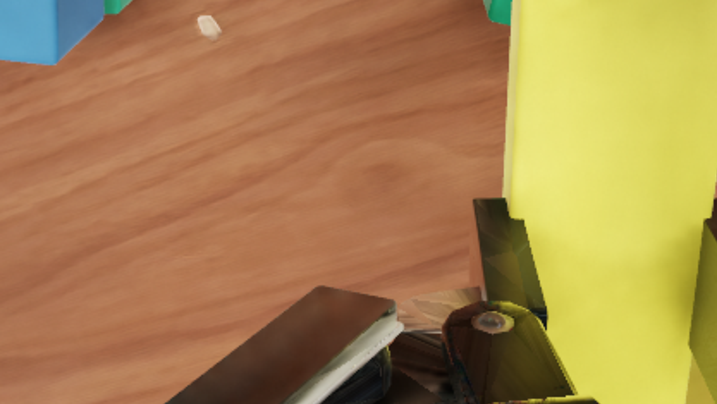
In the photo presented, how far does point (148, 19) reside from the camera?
0.739 feet

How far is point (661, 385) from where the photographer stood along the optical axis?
0.17 metres

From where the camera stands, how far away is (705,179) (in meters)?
0.15

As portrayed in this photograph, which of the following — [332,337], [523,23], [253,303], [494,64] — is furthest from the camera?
[253,303]

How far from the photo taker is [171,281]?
0.25 metres

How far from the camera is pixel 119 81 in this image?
0.757 feet

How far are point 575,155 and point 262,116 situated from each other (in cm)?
9.6

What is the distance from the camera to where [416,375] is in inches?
4.86

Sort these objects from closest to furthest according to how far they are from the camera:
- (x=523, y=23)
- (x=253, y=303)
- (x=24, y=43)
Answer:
(x=523, y=23)
(x=24, y=43)
(x=253, y=303)

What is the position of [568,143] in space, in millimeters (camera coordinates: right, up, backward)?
(29, 8, -151)

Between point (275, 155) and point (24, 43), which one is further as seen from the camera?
point (275, 155)

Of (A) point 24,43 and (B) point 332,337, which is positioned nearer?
(B) point 332,337

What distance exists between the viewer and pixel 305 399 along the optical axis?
10.6 centimetres

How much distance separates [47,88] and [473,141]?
0.304 ft

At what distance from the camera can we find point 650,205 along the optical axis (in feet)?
0.51

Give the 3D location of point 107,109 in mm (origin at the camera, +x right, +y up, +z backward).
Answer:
(-54, 20, -233)

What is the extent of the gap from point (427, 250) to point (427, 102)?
0.115ft

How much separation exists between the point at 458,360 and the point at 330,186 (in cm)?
12.5

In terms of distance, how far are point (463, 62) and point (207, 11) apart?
5.4cm

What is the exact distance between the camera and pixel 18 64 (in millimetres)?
230

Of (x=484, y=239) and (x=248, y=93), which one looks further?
(x=248, y=93)

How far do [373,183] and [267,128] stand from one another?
0.03 metres

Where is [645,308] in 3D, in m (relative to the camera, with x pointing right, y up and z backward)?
(0.043, -0.016, -0.161)
